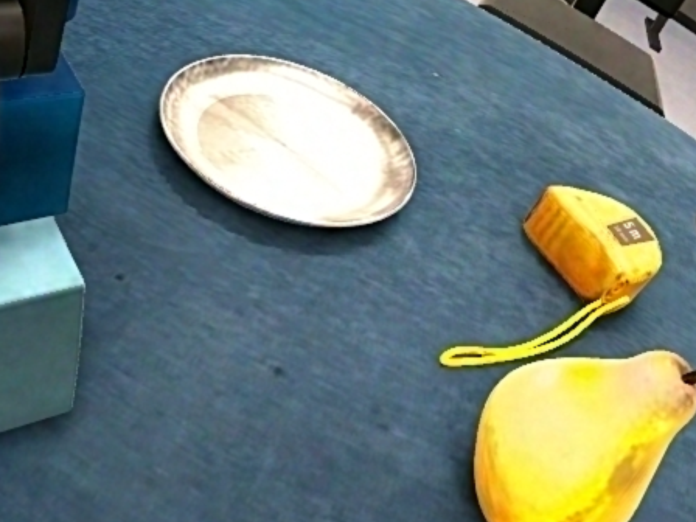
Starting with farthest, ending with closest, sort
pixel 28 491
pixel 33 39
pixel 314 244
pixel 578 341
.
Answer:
1. pixel 578 341
2. pixel 314 244
3. pixel 28 491
4. pixel 33 39

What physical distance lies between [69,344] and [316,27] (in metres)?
0.352

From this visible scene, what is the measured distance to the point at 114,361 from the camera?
9.20 inches

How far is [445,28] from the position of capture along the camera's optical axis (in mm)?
565

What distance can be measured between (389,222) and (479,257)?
51 millimetres

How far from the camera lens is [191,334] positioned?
0.255m

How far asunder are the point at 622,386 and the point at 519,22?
118.8cm

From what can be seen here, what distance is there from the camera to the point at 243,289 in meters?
0.280

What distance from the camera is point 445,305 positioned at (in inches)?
12.60

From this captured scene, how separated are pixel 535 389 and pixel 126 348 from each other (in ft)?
0.468

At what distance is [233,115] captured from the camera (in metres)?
0.358

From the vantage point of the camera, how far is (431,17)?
57.1 cm

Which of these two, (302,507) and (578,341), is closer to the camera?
(302,507)

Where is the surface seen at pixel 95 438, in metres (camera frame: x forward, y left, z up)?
(0.211, 0.082, -0.058)

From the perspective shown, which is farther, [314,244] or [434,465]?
[314,244]

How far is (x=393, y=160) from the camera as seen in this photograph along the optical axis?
0.376 metres

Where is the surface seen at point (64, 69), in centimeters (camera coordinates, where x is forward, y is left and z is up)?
(13.3, 5.9, 4.0)
